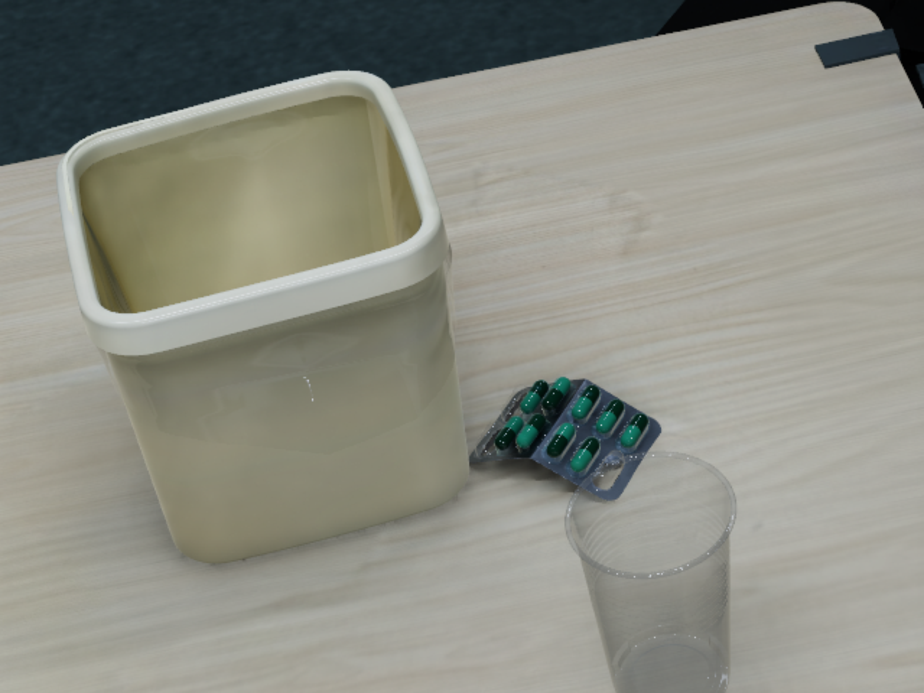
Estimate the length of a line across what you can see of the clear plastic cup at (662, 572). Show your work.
Real size ≈ 5.9 cm
Edges: (583, 572), (730, 572)
Apparent size = 730 - 583 = 147 px
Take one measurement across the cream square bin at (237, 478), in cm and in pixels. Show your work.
Real size ≈ 14.4 cm
Edges: (144, 461), (457, 372)
Apparent size = sqrt((457 - 144)^2 + (461 - 372)^2) = 325 px
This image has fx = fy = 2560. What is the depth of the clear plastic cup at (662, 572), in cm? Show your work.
Depth = focal length * real size / apparent size = 2560 * 5.9 / 147 = 102.7 cm
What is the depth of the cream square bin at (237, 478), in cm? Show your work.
Depth = focal length * real size / apparent size = 2560 * 14.4 / 325 = 113.4 cm
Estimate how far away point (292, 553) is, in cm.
116.6
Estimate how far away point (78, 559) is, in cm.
118.3
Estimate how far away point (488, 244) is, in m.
1.317
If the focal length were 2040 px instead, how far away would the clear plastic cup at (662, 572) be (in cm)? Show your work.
Depth = focal length * real size / apparent size = 2040 * 5.9 / 147 = 81.9 cm
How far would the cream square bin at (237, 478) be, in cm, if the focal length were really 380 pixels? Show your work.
Depth = focal length * real size / apparent size = 380 * 14.4 / 325 = 16.8 cm
